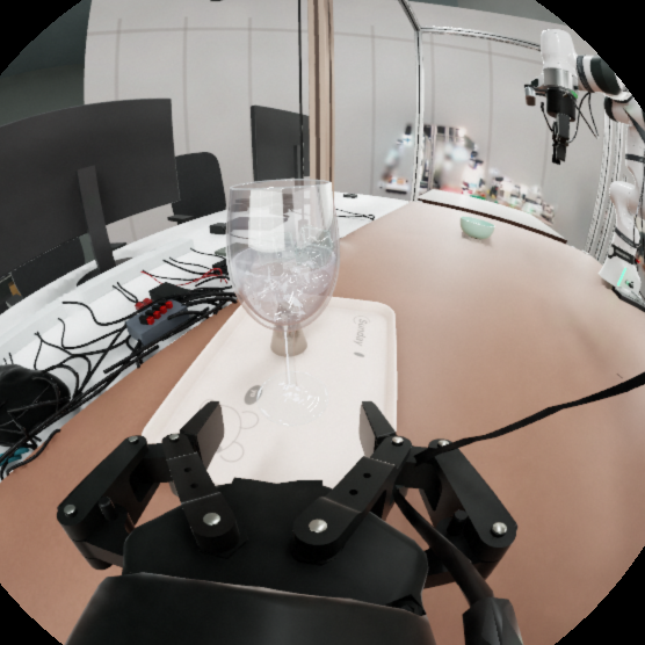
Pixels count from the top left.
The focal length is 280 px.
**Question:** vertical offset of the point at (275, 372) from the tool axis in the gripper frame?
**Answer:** The up/down offset of the point at (275, 372) from the tool axis, in the tool frame, is 2.3 centimeters down.

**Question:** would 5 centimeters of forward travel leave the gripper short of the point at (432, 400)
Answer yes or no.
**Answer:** yes

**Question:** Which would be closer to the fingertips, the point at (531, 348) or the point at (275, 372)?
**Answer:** That's the point at (275, 372).

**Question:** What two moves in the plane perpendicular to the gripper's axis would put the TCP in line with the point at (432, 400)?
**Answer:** In the gripper's own frame, pointing the fingers straight at the point at (432, 400) calls for a shift of 14.0 centimeters right and 4.4 centimeters down.

